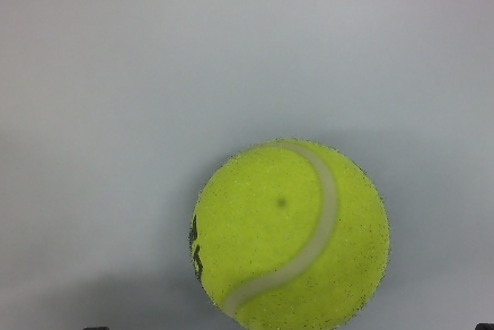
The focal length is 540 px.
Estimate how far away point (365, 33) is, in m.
0.20
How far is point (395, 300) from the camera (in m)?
0.23
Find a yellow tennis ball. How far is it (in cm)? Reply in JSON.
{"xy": [297, 252], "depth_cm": 15.2}
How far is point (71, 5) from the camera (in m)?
0.20
